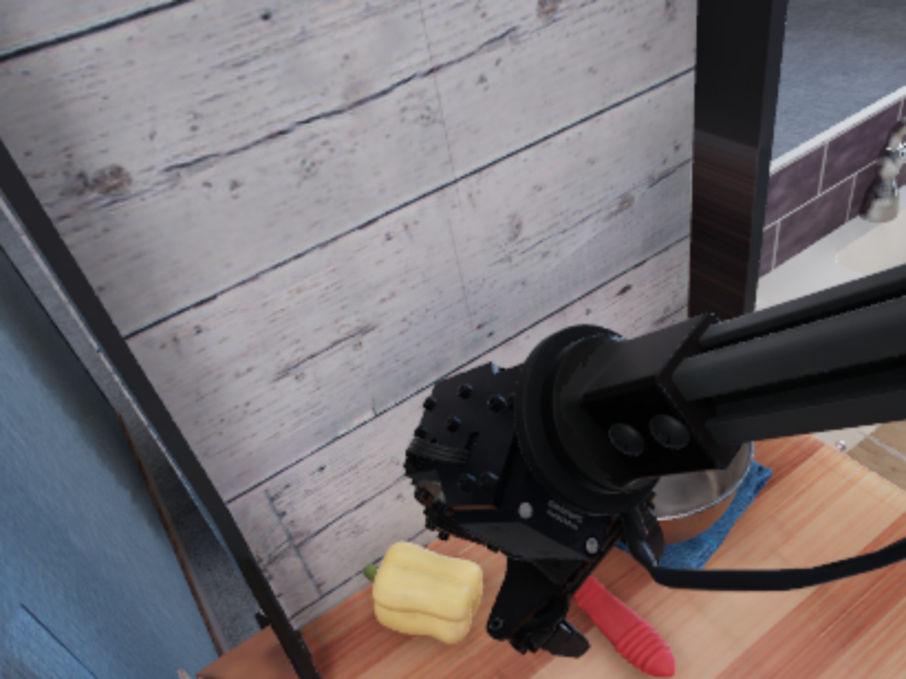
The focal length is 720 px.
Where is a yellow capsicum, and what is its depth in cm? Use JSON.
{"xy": [435, 583], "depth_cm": 39.9}
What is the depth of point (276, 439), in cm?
35.9
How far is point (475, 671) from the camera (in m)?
0.399
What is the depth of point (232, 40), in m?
0.261
